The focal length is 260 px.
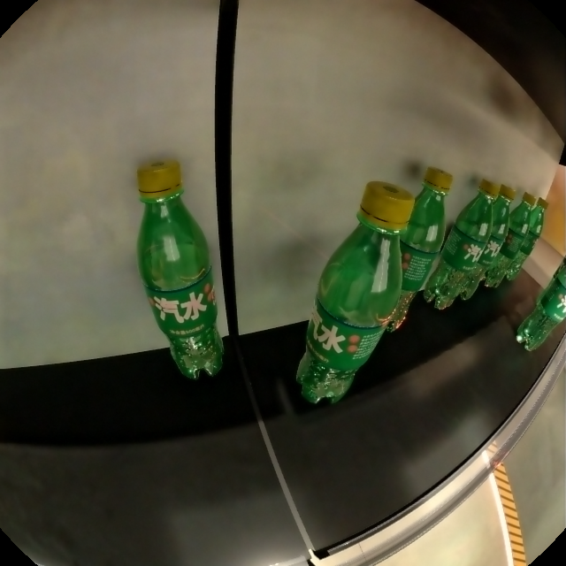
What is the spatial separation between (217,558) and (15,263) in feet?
1.101

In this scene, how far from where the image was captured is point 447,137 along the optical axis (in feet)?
0.751

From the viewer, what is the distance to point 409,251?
257mm

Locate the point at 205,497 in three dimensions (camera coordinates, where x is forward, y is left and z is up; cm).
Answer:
(17.6, 7.3, -20.2)

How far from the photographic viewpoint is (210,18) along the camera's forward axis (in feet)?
0.346

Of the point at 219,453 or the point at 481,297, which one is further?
the point at 481,297

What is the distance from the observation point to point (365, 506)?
0.176 m

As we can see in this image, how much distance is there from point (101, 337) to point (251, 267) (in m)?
0.206

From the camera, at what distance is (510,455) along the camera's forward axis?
63.2cm

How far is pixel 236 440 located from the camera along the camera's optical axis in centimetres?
22.6

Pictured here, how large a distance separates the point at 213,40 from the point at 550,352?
71.3 centimetres

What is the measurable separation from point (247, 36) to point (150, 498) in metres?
0.397

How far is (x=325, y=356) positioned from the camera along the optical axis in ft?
0.648

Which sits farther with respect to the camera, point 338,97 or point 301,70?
point 338,97

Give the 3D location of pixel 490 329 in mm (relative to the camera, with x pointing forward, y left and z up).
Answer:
(363, -382, -86)

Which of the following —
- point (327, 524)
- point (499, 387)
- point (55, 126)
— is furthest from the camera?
point (499, 387)

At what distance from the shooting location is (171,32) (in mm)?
104

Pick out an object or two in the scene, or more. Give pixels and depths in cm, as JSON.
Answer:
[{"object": "green bottle", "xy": [354, 314], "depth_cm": 15.9}]
